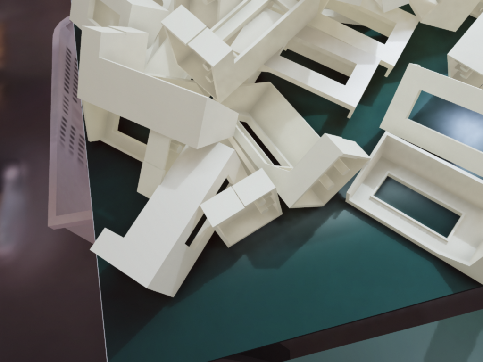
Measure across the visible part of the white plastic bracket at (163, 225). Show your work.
Actual size ~ 10.4 cm
Opposite edges: (129, 276), (219, 142)
Size in pixels = sqrt((219 - 129)**2 + (276 - 142)**2) = 161 px
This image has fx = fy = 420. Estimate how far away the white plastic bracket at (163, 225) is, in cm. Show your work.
Depth = focal length * actual size / size in pixels = 420 * 10.4 / 161 = 27.1 cm
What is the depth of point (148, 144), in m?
0.279
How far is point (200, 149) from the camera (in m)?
0.284
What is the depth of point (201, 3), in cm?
34.2
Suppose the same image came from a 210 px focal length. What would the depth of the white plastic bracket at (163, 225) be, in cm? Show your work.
Depth = focal length * actual size / size in pixels = 210 * 10.4 / 161 = 13.6 cm
